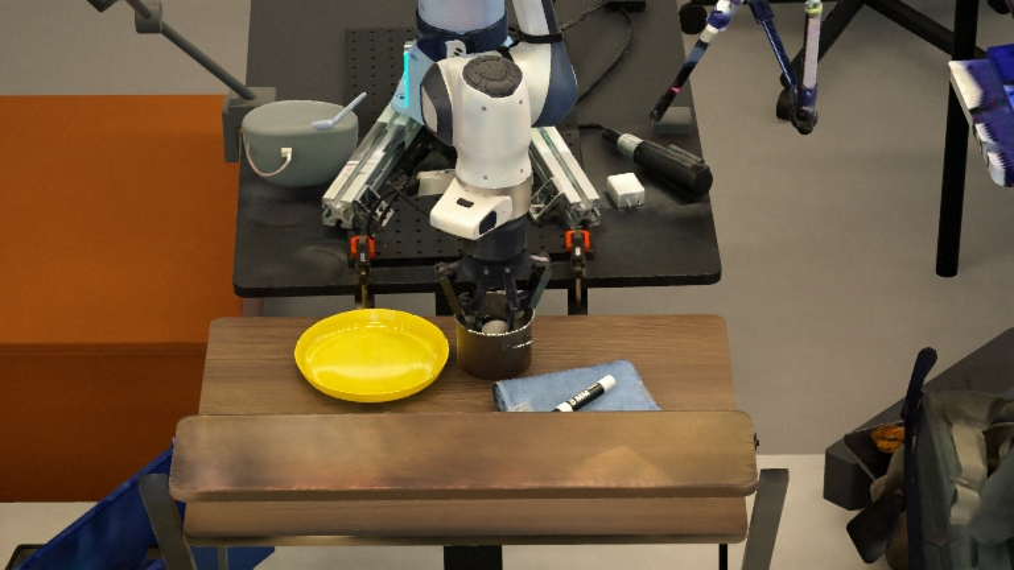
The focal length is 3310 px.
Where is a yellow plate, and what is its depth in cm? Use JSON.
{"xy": [334, 358], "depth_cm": 395.4}
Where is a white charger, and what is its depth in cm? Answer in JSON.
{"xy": [629, 185], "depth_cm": 419.7}
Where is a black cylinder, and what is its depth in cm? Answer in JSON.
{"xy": [670, 169], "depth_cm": 421.0}
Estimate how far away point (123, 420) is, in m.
4.807
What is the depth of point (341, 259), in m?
4.095
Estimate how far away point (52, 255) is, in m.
4.918
